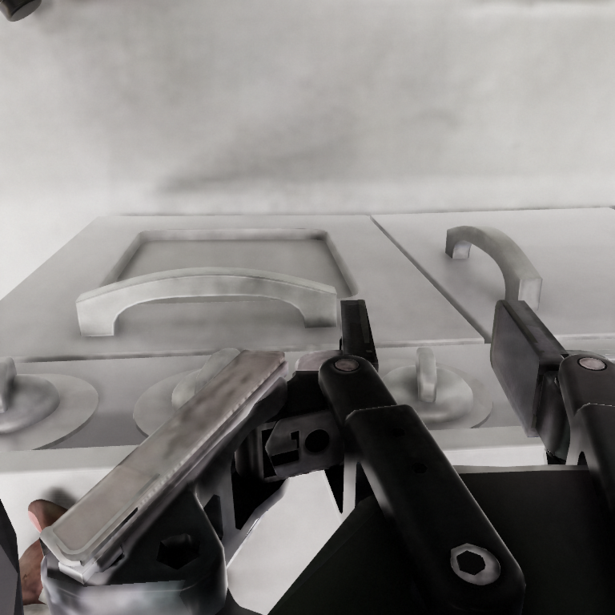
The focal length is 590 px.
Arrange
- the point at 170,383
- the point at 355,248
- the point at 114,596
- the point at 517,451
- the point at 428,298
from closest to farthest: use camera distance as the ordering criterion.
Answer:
the point at 114,596, the point at 517,451, the point at 170,383, the point at 428,298, the point at 355,248

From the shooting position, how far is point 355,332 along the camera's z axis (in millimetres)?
145

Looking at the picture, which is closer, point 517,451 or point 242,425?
point 242,425

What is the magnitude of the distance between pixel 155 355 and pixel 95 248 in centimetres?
19.4

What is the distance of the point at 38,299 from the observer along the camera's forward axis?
12.84 inches

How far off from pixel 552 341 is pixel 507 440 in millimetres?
60

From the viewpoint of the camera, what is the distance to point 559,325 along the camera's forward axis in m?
0.288

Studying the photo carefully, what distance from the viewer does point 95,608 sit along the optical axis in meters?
0.073

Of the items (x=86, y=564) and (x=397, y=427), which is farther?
(x=397, y=427)

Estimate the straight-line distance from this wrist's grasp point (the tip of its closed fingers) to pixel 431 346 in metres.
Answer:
0.101

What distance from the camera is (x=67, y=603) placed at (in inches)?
2.91

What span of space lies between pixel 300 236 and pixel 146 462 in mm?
412

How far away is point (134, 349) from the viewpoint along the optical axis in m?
0.264

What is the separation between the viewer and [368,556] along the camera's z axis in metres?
0.081

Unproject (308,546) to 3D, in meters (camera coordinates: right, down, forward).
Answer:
(0.000, 0.077, 0.192)

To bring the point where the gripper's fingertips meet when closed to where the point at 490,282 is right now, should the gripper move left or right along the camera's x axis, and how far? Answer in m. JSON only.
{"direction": "right", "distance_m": 0.075}

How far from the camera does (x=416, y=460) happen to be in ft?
0.292

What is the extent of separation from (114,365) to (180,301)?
0.100 m

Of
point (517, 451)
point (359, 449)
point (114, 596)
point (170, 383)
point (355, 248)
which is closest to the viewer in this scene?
point (114, 596)

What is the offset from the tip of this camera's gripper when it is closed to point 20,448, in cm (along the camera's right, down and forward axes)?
(-12.8, 4.0, 2.2)

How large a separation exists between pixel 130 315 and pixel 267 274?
77 millimetres

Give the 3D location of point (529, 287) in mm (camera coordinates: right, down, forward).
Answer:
(114, -10, 303)

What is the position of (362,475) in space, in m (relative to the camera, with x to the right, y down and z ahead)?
(0.009, 0.029, 0.101)

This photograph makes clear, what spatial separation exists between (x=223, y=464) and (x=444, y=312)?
0.734 ft

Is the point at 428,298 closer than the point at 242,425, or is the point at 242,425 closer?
the point at 242,425

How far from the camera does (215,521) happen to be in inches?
4.09

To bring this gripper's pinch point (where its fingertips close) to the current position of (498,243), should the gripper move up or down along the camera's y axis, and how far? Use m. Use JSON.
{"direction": "up", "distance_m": 0.042}
